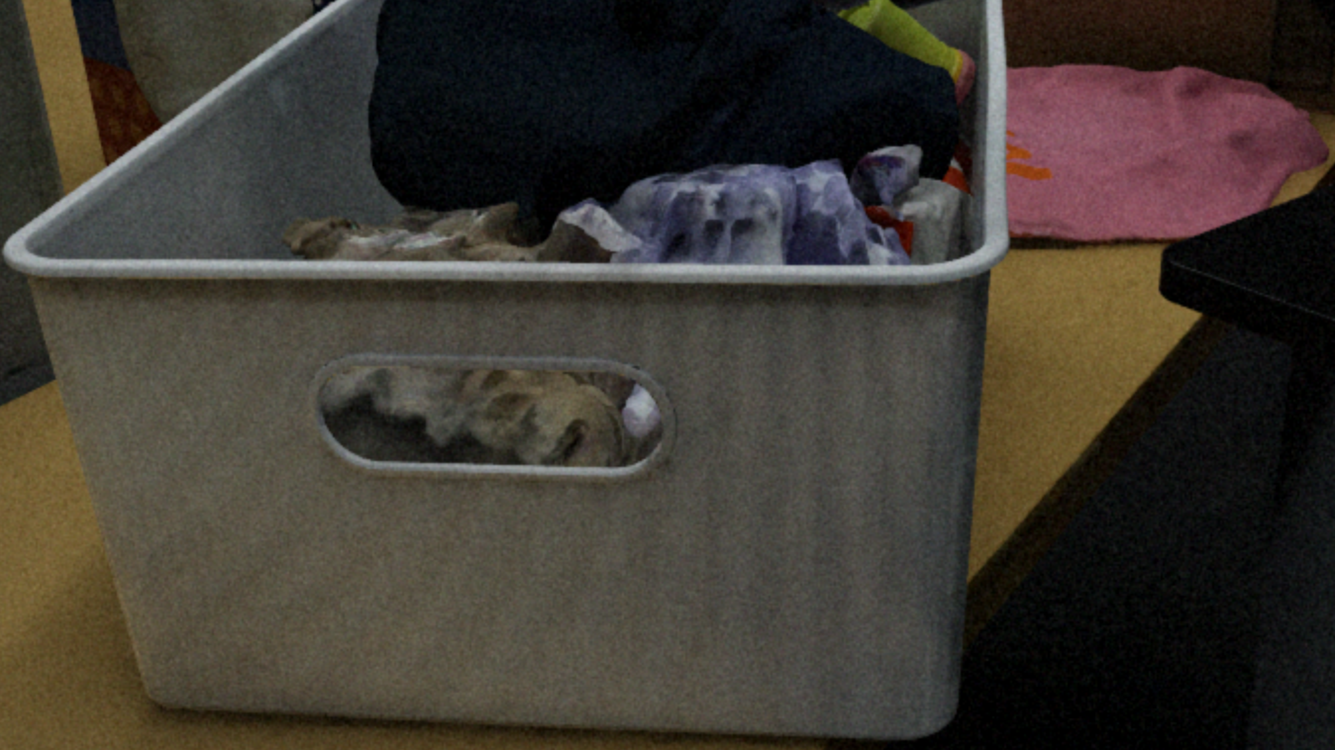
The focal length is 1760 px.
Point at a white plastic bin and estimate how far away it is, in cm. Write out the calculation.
Pixel: (240, 515)
Edges: (51, 363), (983, 363)
Size in the image = 983 - 51 = 932 px
Actual size: about 27.2 cm
Depth = focal length * actual size / size in the image = 1760 * 27.2 / 932 = 51.4 cm
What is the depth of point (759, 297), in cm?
48.0
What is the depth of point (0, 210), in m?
0.804
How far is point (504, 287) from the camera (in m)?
0.489
